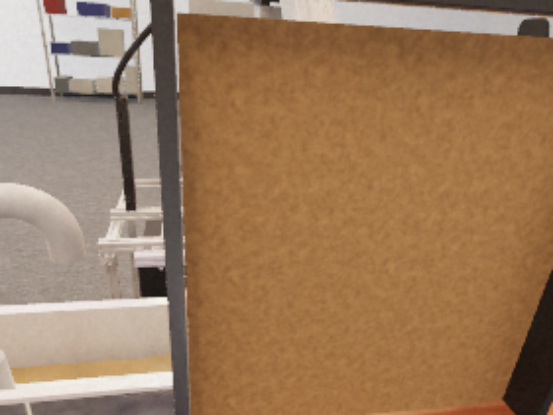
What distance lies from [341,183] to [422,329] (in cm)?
16.5

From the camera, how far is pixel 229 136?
28.5 centimetres

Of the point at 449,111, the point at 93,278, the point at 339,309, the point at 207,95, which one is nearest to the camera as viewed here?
the point at 207,95

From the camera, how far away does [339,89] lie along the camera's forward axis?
0.289 meters

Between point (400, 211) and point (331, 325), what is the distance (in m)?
0.111

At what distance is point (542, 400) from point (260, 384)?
10.32 inches

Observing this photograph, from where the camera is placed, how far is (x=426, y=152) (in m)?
0.319

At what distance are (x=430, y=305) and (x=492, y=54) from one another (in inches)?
7.93

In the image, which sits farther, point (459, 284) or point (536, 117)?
point (459, 284)

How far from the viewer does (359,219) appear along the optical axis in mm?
328

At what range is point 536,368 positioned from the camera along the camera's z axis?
398mm

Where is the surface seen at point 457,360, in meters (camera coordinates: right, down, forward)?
(0.172, 0.147, 0.403)

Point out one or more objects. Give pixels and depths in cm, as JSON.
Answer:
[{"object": "tap spout", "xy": [4, 199], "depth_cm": 30.5}]

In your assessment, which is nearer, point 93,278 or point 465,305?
point 465,305

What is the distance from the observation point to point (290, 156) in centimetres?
29.8

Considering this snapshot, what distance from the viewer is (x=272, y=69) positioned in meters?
0.276

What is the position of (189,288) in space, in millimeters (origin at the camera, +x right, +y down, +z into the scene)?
(-65, 61, 320)

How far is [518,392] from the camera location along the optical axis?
41.8 centimetres
